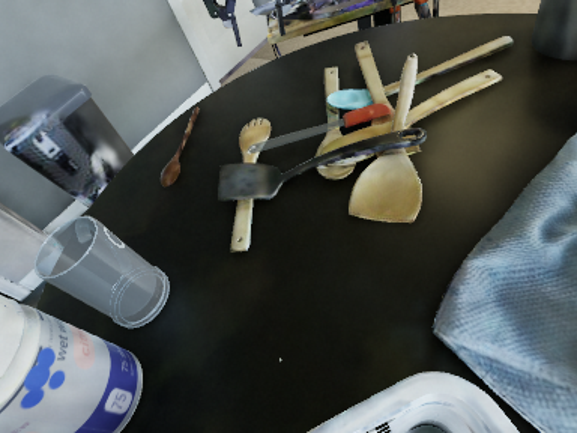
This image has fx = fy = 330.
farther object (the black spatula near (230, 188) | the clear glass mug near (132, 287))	The black spatula.
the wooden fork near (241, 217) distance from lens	51.0cm.
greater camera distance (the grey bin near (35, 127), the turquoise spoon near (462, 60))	The grey bin.
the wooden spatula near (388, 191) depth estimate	46.4cm.
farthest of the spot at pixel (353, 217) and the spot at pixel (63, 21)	The spot at pixel (63, 21).
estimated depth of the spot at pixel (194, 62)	215.4cm.
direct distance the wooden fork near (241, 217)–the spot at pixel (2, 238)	160.3cm.
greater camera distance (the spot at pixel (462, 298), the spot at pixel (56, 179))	The spot at pixel (56, 179).
